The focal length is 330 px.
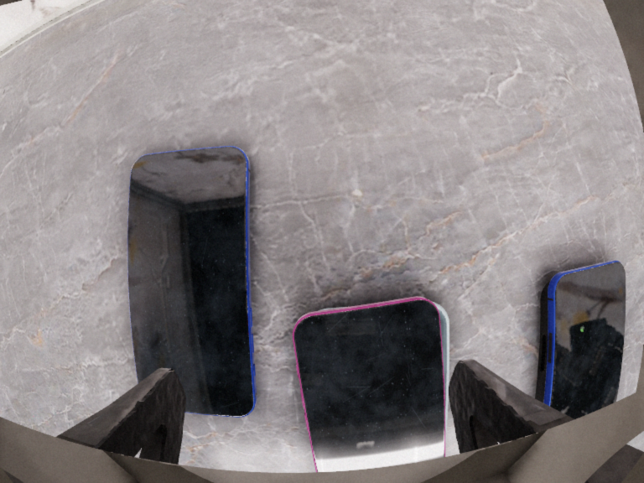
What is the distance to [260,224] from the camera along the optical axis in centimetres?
16.9

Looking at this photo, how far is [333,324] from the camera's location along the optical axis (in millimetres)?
147

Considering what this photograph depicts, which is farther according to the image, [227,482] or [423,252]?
[423,252]

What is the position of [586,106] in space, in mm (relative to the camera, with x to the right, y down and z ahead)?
(196, -100, 172)

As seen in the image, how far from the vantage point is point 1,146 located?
174mm

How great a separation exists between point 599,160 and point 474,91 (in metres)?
0.111

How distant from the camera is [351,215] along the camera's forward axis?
6.66 inches

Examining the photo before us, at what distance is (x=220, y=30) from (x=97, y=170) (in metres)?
0.120

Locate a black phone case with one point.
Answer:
(542, 323)

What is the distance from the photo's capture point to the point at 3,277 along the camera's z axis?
169 mm

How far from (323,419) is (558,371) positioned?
13.7 centimetres

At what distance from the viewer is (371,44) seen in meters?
0.174

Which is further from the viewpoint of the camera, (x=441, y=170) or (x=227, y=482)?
(x=441, y=170)

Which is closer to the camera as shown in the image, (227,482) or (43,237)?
(227,482)

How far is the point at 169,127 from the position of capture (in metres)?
0.172

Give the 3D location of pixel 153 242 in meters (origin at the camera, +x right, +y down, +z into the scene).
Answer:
(-0.091, 0.001, 0.160)

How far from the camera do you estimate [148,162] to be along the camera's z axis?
16.2 cm

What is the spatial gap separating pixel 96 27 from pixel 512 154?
0.318 meters
